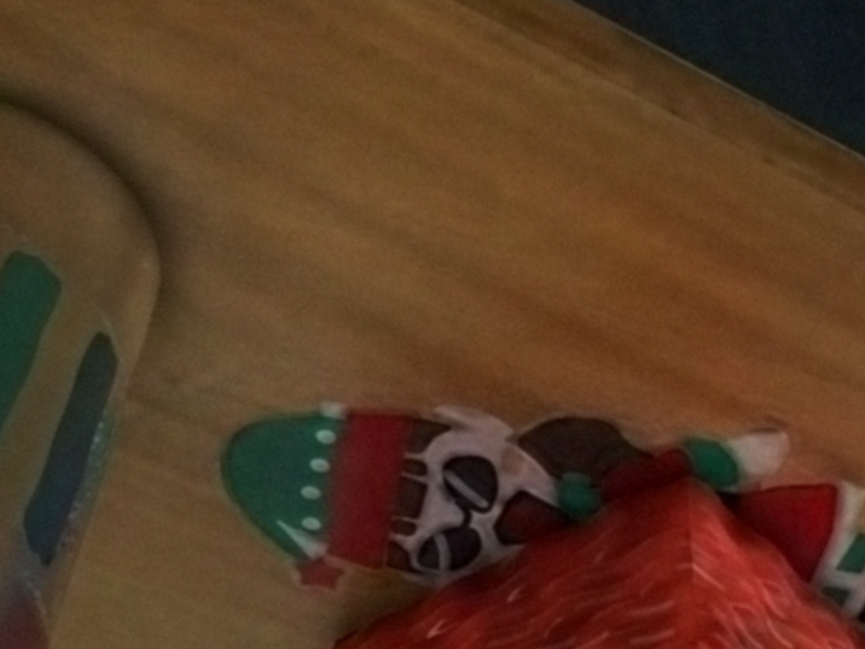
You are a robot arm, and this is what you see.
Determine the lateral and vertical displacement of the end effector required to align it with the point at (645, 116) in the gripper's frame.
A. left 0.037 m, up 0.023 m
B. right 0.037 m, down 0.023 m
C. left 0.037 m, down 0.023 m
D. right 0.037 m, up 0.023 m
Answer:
D.
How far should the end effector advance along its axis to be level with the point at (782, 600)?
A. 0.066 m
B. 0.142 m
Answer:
B.
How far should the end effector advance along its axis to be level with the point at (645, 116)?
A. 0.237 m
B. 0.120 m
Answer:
B.
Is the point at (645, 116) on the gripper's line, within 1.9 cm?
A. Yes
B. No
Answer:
B.
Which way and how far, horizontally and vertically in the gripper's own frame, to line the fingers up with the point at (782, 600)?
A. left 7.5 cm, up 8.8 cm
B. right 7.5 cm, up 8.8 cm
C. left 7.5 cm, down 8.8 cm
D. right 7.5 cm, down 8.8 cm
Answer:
D.
